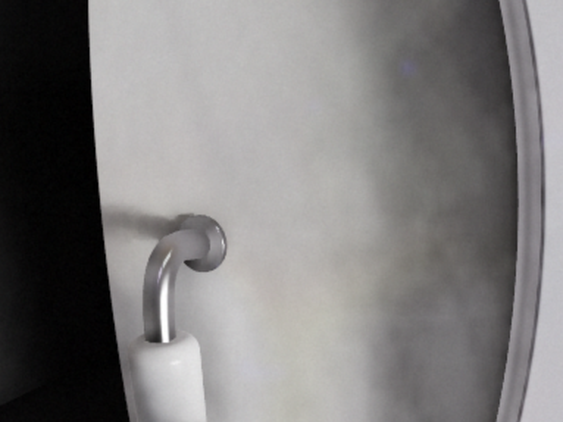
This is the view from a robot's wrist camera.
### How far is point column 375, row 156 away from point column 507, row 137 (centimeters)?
Roughly 3.1 cm

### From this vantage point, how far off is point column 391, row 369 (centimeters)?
Roughly 10.4 cm

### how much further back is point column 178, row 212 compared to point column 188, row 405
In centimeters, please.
Roughly 2.5 cm

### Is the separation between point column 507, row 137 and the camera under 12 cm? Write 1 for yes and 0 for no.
1

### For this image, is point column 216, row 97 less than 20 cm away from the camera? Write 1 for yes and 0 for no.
1

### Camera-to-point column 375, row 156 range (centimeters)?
Roughly 10.2 cm

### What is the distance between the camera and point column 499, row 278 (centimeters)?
Roughly 9.3 cm

